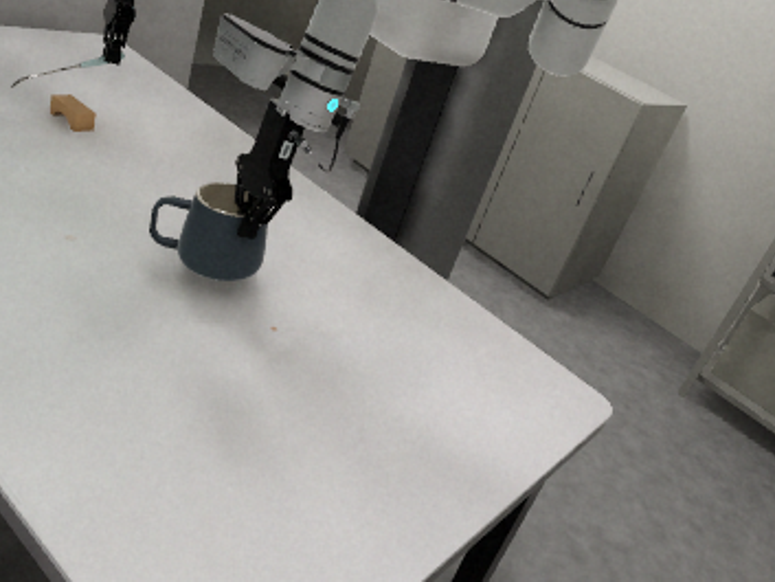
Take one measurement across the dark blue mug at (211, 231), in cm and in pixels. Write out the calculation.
Actual span ≈ 12.8 cm
Edges: (149, 231), (267, 231)
Span in the image = 267 - 149 = 118 px
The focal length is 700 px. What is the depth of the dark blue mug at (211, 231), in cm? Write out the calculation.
Distance from the camera = focal length · actual span / span in the image = 700 · 12.8 / 118 = 75.9 cm
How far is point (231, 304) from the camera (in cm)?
78.3
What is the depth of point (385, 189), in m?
1.30
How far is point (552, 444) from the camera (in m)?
0.78
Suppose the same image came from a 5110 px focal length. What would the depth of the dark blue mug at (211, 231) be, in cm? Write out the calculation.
Distance from the camera = focal length · actual span / span in the image = 5110 · 12.8 / 118 = 554.3 cm
